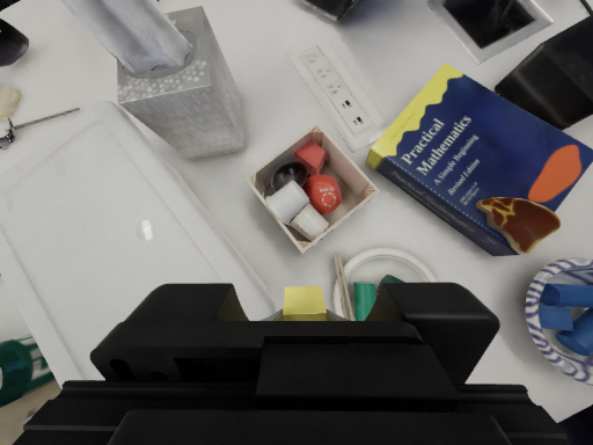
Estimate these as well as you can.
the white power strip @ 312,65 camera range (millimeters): 362
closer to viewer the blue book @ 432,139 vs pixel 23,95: blue book @ 432,139
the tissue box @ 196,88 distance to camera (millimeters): 215
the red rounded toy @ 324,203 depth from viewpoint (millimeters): 274
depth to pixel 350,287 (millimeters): 293
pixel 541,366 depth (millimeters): 266
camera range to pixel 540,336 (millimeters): 238
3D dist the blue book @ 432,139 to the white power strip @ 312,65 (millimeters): 254
